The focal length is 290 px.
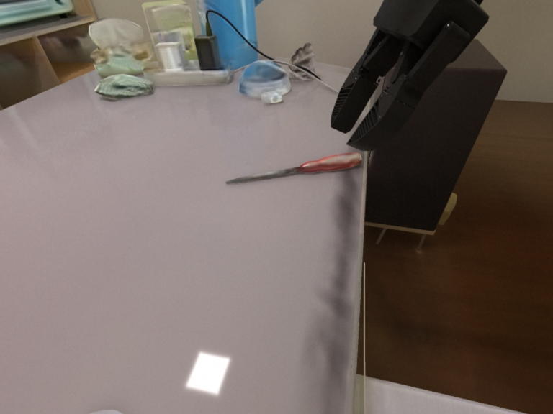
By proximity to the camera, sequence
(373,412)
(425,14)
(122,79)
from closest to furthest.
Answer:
(425,14)
(373,412)
(122,79)

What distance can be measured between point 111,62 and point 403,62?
0.693 meters

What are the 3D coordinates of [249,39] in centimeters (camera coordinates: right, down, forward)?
(-6.3, -39.5, 68.8)

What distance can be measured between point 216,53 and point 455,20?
1.569 ft

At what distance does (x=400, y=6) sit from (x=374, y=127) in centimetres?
10.7

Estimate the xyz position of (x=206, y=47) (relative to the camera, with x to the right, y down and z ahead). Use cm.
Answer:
(-14.2, -32.2, 59.1)

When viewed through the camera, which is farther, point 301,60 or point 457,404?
point 301,60

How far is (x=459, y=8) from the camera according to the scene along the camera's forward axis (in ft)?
0.760

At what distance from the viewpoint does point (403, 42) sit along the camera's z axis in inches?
11.41

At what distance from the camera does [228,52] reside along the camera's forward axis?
68.4 cm

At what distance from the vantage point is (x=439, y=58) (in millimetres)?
245

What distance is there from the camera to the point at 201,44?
23.13 inches

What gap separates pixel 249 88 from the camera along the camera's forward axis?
1.873 ft

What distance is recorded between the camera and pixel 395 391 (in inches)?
10.41

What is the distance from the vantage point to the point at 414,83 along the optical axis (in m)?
0.259

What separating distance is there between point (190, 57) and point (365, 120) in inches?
25.26

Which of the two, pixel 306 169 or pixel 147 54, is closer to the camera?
pixel 306 169
